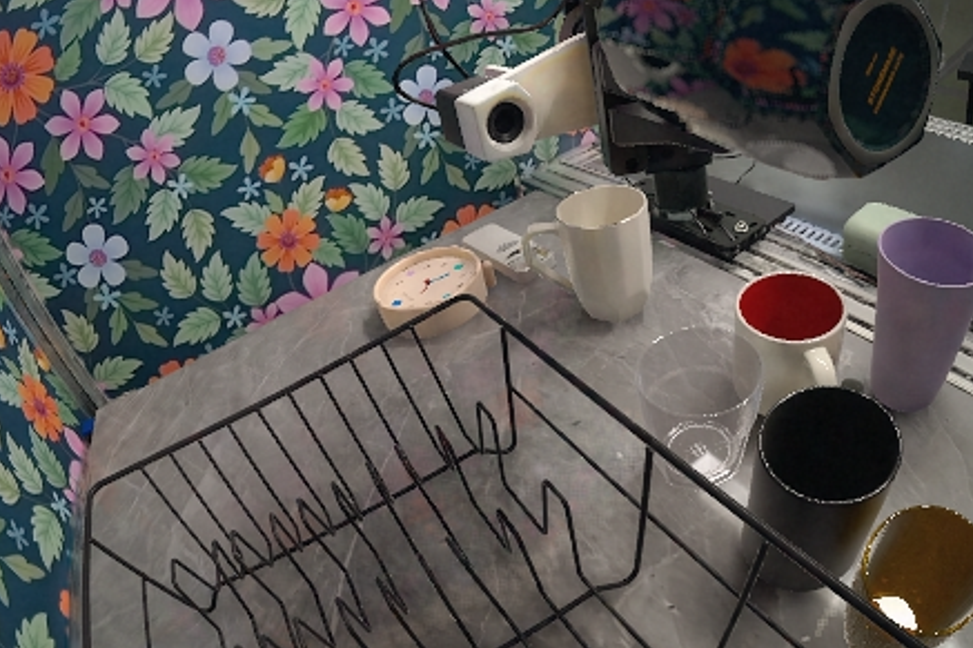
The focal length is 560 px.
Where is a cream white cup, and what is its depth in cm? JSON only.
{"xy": [611, 270], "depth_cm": 47.9}
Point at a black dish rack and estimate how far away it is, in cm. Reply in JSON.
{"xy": [887, 629], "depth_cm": 13.7}
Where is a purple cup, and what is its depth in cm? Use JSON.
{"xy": [936, 259], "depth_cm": 31.7}
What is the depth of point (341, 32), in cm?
68.9
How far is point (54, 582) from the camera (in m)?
0.378
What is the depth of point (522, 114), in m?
0.259
